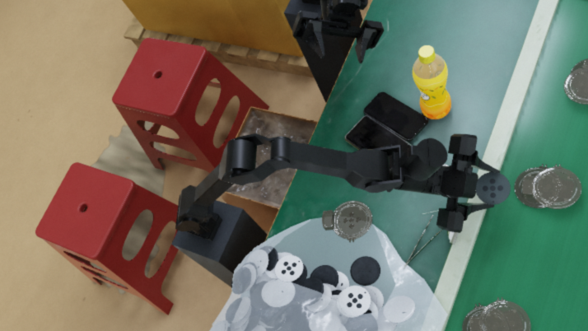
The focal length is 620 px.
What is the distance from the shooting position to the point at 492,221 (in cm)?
129.8

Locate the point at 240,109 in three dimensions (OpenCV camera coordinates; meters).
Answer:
(-0.205, -0.213, 2.340)

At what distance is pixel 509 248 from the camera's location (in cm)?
126.5

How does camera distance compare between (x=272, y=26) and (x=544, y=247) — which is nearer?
(x=544, y=247)

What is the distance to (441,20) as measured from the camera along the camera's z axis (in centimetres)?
154.0

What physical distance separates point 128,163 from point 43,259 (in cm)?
53.4

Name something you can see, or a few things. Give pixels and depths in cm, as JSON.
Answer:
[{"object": "black phone", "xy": [384, 111], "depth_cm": 146.2}, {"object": "grey-brown metallic component", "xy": [585, 87], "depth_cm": 134.1}, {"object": "red stool", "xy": [150, 79], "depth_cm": 212.9}]

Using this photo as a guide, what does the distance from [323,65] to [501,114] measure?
2.130 feet

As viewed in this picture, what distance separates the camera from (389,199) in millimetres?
1371

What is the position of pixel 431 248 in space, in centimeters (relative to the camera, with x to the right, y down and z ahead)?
(28.4, 17.2, 129.6)

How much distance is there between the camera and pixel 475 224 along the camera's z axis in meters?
1.29

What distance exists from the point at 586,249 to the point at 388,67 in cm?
60.3

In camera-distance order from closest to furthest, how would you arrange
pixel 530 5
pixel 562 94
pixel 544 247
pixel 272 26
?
1. pixel 544 247
2. pixel 562 94
3. pixel 530 5
4. pixel 272 26

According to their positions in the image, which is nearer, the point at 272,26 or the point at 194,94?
the point at 194,94

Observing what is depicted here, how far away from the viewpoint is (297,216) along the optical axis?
1417mm

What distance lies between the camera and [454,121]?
1.41 meters

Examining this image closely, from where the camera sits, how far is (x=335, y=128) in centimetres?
149.2

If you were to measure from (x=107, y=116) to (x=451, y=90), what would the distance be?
1.77 metres
